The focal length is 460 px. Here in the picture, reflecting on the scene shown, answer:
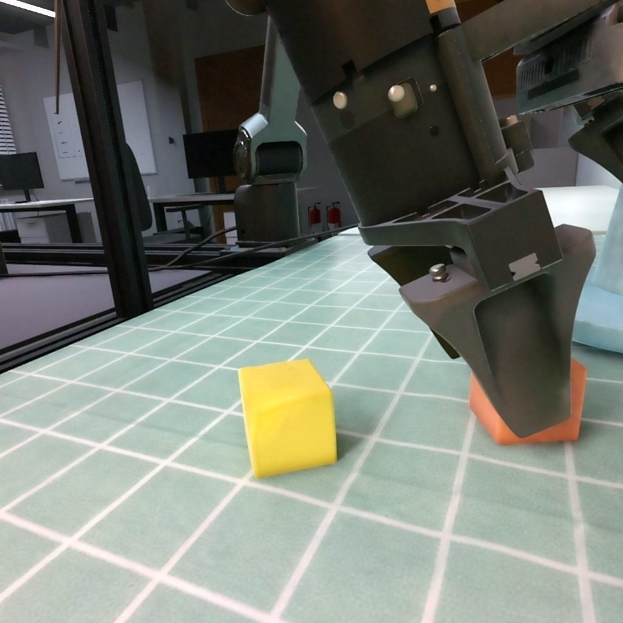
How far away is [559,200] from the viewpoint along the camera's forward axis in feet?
4.14

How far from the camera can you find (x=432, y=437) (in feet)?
0.67

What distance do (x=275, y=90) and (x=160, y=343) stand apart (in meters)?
0.41

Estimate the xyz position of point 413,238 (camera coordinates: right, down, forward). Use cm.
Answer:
(3.2, -2.3, 14.5)

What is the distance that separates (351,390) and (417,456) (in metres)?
0.07

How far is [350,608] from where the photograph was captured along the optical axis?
12.7 cm

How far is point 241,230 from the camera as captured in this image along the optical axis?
71.5cm

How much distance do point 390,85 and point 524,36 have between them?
0.05m

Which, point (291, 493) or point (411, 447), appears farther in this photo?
point (411, 447)

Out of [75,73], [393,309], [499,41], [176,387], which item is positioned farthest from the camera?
[75,73]

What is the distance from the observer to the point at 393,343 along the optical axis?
1.028 ft

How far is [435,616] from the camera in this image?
124 mm

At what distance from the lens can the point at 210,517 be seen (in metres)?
0.16

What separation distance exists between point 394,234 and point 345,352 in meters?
0.16

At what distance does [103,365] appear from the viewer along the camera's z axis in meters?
0.31

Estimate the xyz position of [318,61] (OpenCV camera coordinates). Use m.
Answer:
(0.002, -0.079, 0.146)

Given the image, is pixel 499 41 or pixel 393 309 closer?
pixel 499 41

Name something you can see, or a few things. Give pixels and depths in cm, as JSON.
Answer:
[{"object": "yellow block", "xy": [279, 392], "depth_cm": 18.4}]
